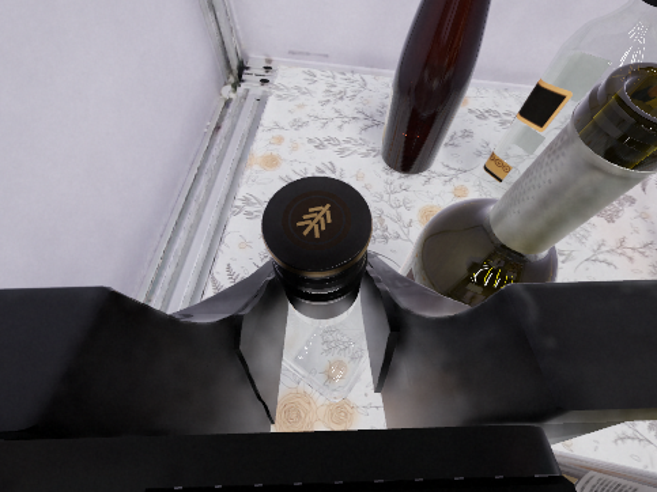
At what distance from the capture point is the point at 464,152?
0.445 metres

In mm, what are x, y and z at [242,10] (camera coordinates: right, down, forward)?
(-124, -346, 482)

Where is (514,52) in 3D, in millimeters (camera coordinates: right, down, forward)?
(271, -282, 472)

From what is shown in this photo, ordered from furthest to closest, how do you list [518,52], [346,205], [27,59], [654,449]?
[518,52] > [654,449] > [27,59] > [346,205]

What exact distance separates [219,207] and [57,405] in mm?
429

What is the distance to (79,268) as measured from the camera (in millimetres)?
328

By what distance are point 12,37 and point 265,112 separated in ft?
0.917

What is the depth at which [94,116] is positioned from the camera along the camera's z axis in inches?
12.42

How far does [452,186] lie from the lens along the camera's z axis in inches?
16.60

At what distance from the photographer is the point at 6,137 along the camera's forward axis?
242 millimetres

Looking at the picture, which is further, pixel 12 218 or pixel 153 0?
pixel 153 0

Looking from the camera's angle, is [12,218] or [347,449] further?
[12,218]

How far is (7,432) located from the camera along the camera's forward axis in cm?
2.5

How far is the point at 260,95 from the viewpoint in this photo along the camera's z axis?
1.674ft

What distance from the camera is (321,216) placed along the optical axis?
8.6 cm

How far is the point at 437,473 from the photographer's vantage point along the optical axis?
0.87 inches

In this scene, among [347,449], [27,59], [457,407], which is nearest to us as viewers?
[347,449]

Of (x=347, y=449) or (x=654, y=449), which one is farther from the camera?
(x=654, y=449)

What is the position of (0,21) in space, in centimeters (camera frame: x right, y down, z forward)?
(-22.2, -15.3, 22.6)

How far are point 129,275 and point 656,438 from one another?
1.874 ft

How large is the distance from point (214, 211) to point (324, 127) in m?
0.191

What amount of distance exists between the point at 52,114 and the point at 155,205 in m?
0.170
